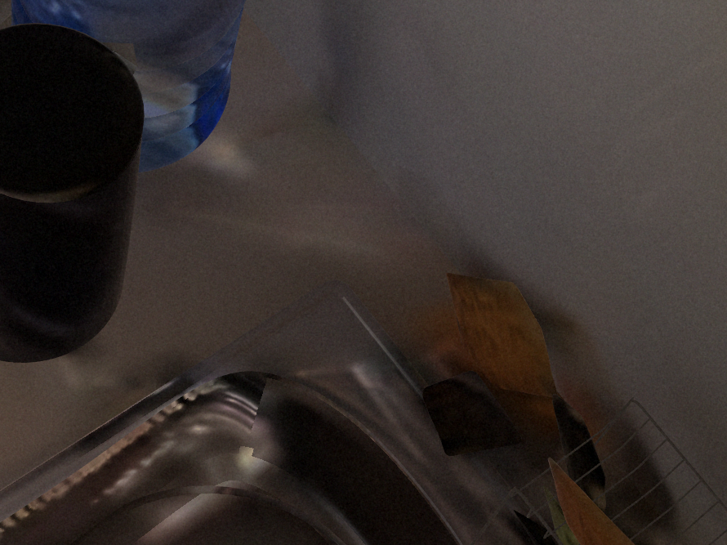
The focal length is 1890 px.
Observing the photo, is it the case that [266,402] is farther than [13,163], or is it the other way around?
[266,402]

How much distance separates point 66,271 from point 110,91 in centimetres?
13.5

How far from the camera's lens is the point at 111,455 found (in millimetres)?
1457

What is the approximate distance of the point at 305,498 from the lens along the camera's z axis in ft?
5.276

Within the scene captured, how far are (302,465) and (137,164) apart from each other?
1.357 ft

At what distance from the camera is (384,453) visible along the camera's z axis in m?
1.493

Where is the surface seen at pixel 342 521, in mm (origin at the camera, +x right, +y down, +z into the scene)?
(-18, 211, 1600)

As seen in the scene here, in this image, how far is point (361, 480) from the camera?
1.548m

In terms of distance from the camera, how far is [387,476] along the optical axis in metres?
1.510

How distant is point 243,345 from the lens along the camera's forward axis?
1505 millimetres

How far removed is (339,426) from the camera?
1.515 meters

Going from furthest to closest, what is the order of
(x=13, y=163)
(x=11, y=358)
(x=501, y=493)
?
(x=501, y=493) → (x=11, y=358) → (x=13, y=163)

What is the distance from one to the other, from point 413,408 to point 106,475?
0.248 metres

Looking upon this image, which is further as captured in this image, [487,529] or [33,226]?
[487,529]

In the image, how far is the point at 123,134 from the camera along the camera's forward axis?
1235mm

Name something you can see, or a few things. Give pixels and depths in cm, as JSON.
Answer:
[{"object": "black electric kettle", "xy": [41, 175], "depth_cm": 120.7}]

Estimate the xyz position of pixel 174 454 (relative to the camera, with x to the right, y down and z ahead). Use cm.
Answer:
(-15.7, 15.1, 156.4)

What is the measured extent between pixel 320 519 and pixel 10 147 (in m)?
0.524
